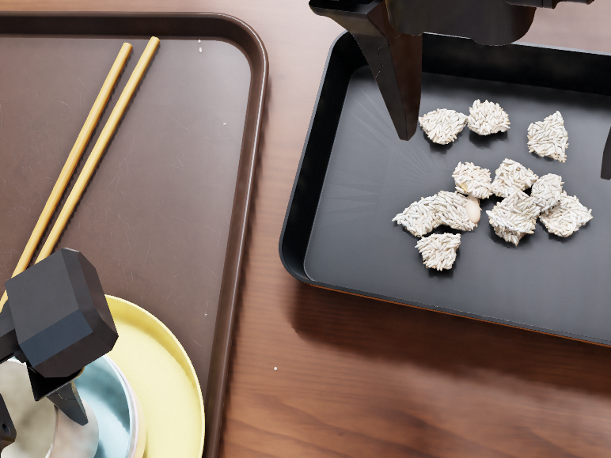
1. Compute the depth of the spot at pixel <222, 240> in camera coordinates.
That's 61.3 centimeters.
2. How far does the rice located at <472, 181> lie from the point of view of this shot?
The camera is 58.6 centimeters from the rice located at <472, 181>.
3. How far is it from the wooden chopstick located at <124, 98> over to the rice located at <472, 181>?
About 26.2 centimeters apart.
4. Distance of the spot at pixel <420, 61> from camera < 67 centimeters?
Yes
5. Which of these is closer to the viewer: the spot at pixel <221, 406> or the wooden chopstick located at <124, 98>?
The spot at pixel <221, 406> is the nearer one.
